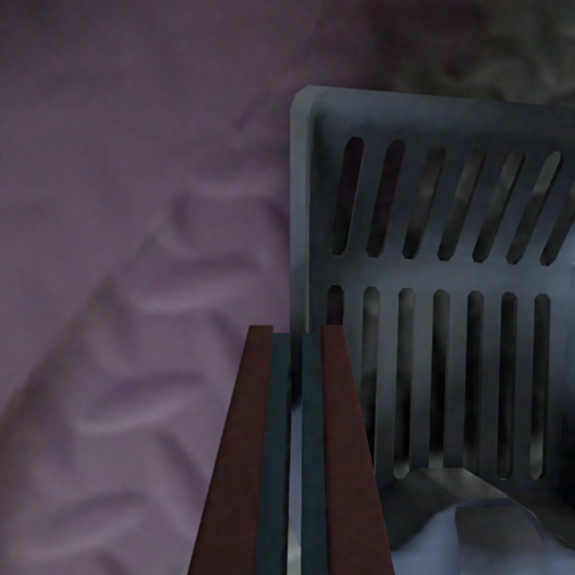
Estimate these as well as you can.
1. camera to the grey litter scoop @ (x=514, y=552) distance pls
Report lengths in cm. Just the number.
9.3
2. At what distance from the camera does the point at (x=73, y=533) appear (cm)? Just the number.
11.7
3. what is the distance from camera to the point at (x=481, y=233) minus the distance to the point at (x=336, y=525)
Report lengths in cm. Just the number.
8.5
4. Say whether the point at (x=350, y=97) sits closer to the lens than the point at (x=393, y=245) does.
yes
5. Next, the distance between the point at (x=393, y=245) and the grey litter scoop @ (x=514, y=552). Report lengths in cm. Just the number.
7.3
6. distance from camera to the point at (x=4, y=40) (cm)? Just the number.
12.5
